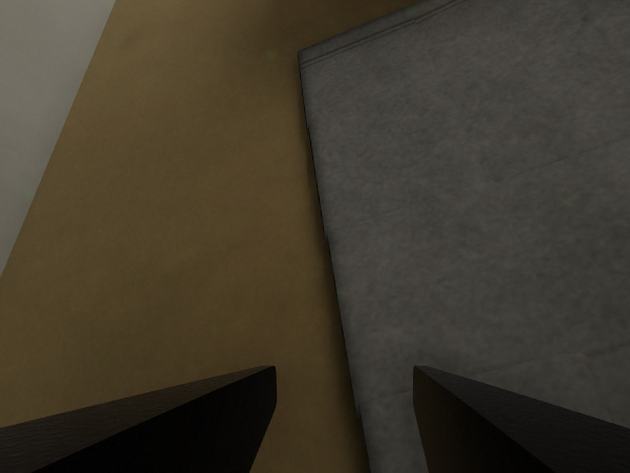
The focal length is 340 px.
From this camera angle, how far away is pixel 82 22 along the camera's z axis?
0.534 meters

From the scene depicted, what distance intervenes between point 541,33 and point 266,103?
0.149 meters

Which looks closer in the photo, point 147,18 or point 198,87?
point 198,87

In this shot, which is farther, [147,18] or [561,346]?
[147,18]

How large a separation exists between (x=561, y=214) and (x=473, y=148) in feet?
0.149

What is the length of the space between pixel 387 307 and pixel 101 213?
0.633ft

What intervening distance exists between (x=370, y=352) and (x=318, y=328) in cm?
2.6

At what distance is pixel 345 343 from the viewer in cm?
12.1

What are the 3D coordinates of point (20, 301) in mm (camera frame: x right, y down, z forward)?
(-162, 39, 223)

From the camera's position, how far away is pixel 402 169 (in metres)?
0.147

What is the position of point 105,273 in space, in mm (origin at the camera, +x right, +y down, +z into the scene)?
(-108, 21, 204)

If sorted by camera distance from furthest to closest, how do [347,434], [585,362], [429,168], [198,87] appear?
1. [198,87]
2. [429,168]
3. [347,434]
4. [585,362]

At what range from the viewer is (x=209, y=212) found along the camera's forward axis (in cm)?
19.3

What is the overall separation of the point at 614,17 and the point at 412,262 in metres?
0.138

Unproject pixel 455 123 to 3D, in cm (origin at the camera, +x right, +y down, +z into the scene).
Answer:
(6.5, -5.0, 14.7)

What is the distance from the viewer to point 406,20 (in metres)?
0.195

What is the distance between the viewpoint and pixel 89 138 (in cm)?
28.4

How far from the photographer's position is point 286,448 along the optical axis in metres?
0.118

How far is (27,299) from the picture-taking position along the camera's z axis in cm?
22.1

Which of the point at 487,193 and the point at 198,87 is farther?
the point at 198,87

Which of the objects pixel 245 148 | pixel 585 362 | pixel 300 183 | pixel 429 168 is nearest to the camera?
pixel 585 362

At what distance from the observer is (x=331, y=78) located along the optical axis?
0.197m

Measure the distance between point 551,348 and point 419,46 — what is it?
0.161 metres
